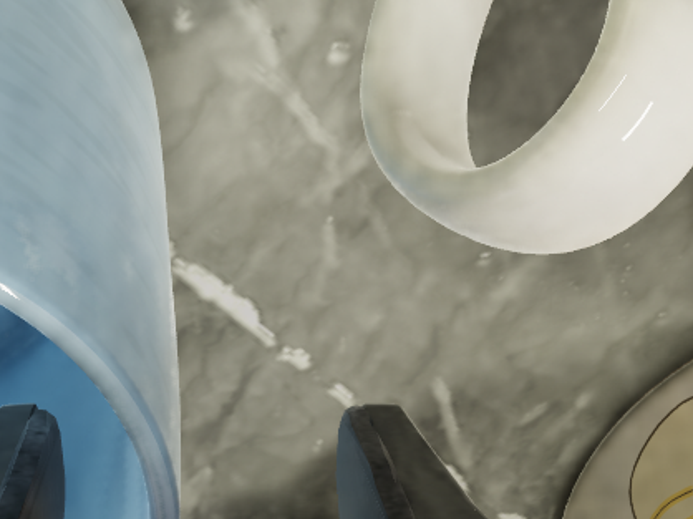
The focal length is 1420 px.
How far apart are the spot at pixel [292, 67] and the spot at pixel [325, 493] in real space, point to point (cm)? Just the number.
9.4

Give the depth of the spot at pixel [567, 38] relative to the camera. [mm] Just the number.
227

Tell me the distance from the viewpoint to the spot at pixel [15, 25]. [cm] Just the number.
15.6

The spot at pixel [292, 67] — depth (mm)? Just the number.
219

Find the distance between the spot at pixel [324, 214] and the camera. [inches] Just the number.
9.3

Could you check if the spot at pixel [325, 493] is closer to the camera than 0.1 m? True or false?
False

